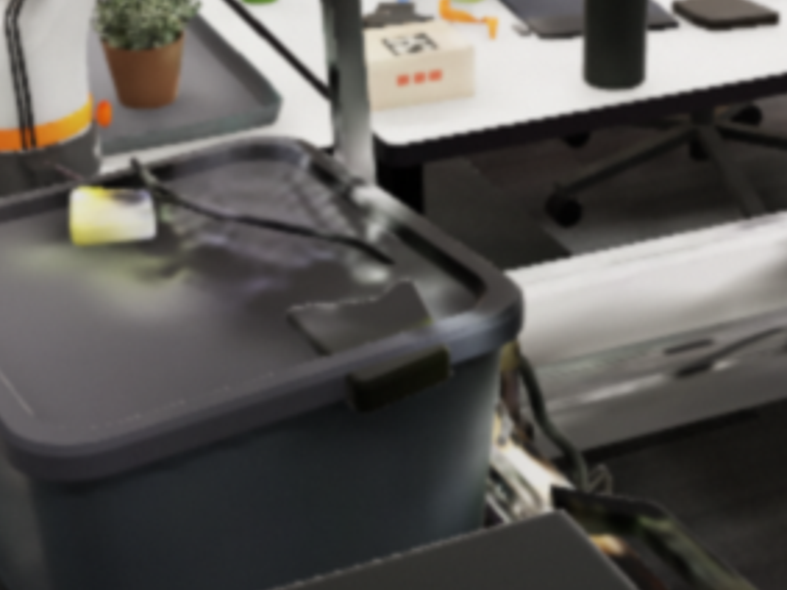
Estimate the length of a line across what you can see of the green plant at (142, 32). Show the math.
True span: about 9.9 cm
Opposite edges: (94, 19), (183, 43)
Span in the image = sqrt((183 - 94)^2 + (43 - 19)^2) = 92 px
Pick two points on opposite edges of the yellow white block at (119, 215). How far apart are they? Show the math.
True span: about 6.3 cm
Opposite edges: (69, 215), (155, 215)
Span in the image = 155 - 69 = 86 px
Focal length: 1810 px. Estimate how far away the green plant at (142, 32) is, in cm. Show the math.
Depth = focal length * true span / span in the image = 1810 * 9.9 / 92 = 194.8 cm
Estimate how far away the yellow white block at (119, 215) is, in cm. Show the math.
Depth = focal length * true span / span in the image = 1810 * 6.3 / 86 = 132.6 cm
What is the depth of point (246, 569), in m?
1.130
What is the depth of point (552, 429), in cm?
165.1
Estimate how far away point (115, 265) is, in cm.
126.9
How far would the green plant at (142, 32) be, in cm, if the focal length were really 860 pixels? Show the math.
Depth = focal length * true span / span in the image = 860 * 9.9 / 92 = 92.5 cm
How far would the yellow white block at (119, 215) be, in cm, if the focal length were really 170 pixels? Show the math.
Depth = focal length * true span / span in the image = 170 * 6.3 / 86 = 12.5 cm
